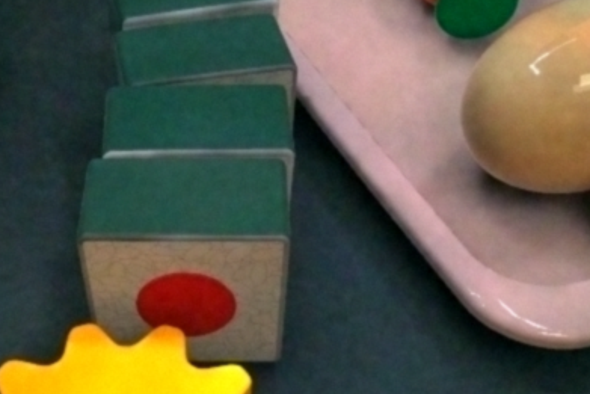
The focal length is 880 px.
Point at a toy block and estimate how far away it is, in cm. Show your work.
Position in the image: (136, 277)
Edges: (79, 260), (289, 260)
Apparent span = 289 - 79 = 210 px
Real span ≈ 3.7 cm
Distance = focal length × real span / apparent span = 880 × 3.7 / 210 = 15.5 cm
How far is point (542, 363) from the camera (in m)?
0.18
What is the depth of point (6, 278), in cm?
19.4
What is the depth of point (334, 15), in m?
0.26
